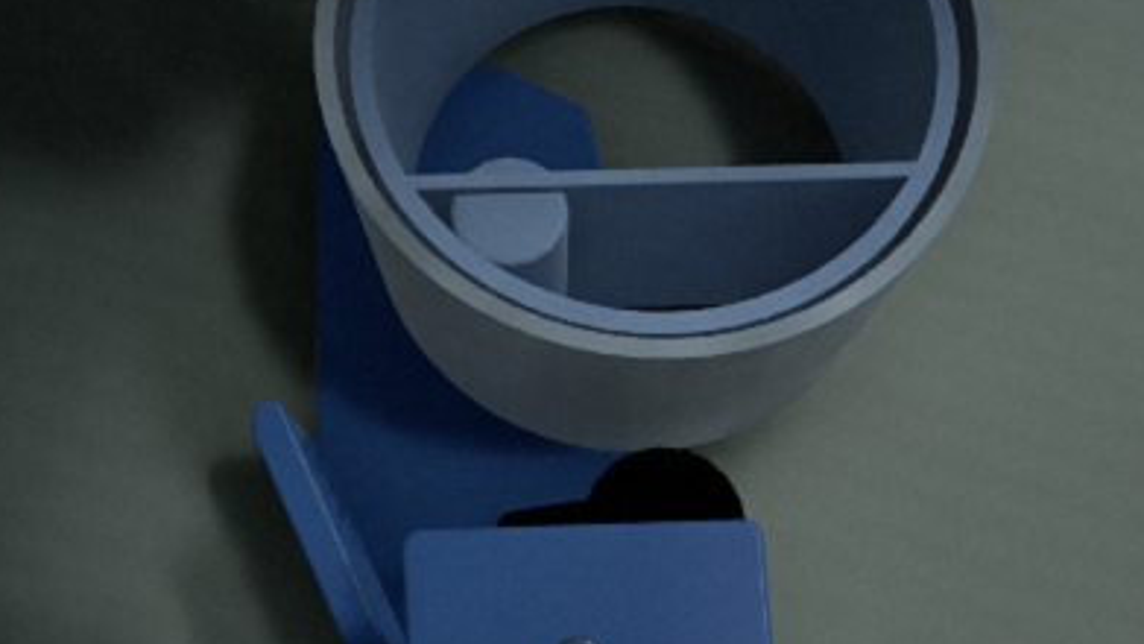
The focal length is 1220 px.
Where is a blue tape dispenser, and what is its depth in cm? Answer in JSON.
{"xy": [592, 622], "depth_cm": 12.4}
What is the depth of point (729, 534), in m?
0.127
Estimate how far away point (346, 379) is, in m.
0.181
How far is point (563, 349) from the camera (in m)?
0.135
